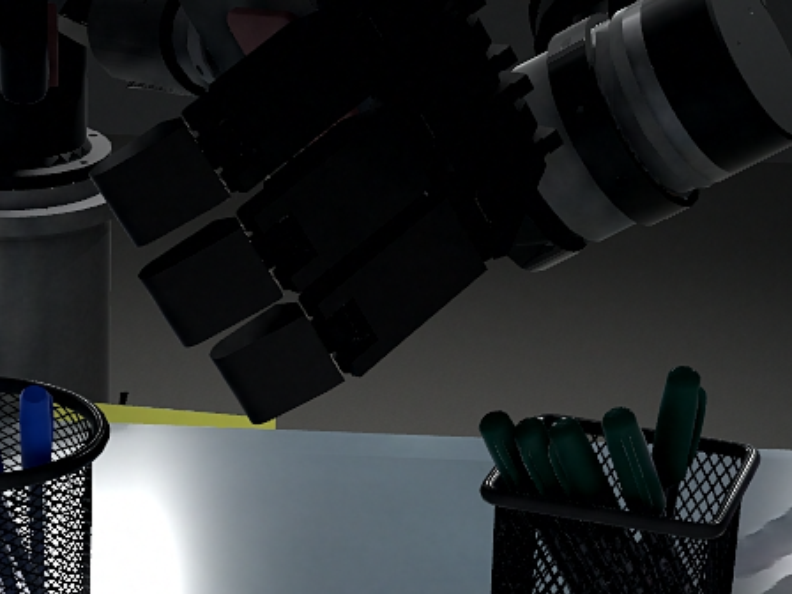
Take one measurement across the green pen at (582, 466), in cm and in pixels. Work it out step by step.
Actual span ≈ 1.4 cm
Edge pixels: (558, 479), (598, 459)
Span in pixels = √((598 − 558)² + (479 − 459)²) = 45 px
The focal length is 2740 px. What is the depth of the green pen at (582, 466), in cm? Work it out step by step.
Distance = focal length × actual span / span in pixels = 2740 × 1.4 / 45 = 85.2 cm
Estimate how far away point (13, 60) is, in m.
0.88
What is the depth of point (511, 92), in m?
0.90
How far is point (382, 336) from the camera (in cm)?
84.2
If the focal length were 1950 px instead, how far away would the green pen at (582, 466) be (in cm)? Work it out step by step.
Distance = focal length × actual span / span in pixels = 1950 × 1.4 / 45 = 60.7 cm
